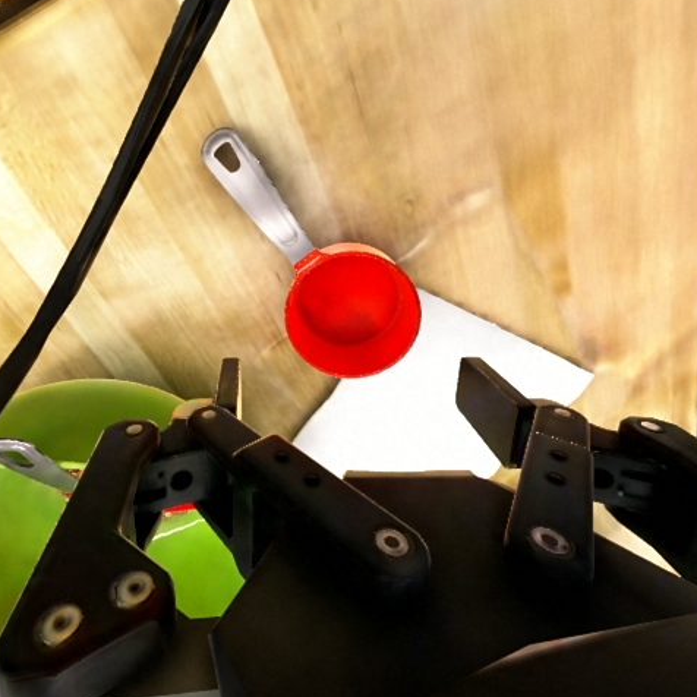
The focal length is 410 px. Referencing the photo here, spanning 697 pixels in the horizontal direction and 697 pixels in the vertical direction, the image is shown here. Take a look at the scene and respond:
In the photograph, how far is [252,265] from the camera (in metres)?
0.206

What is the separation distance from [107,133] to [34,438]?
0.132 m

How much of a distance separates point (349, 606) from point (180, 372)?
20.0 cm

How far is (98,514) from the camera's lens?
7.5 cm

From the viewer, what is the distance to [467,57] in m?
0.169

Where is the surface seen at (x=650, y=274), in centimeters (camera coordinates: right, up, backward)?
(15.9, 4.7, -26.1)

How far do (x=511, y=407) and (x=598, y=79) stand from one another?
15.5 cm

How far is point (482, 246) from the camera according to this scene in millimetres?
228

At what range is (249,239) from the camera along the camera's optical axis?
0.646ft

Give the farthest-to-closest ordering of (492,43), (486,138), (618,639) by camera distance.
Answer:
1. (486,138)
2. (492,43)
3. (618,639)

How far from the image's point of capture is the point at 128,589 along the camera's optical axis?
2.49 inches

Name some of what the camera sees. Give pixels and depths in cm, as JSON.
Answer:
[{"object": "small red measuring cup", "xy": [366, 299], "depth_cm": 22.0}]

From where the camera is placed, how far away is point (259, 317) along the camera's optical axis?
0.745 feet

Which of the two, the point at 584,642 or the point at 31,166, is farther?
the point at 31,166

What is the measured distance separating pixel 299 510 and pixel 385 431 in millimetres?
222

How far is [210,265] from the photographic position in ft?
0.660

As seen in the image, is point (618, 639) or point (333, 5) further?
point (333, 5)

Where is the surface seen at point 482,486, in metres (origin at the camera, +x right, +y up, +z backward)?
(0.026, -0.028, -0.103)
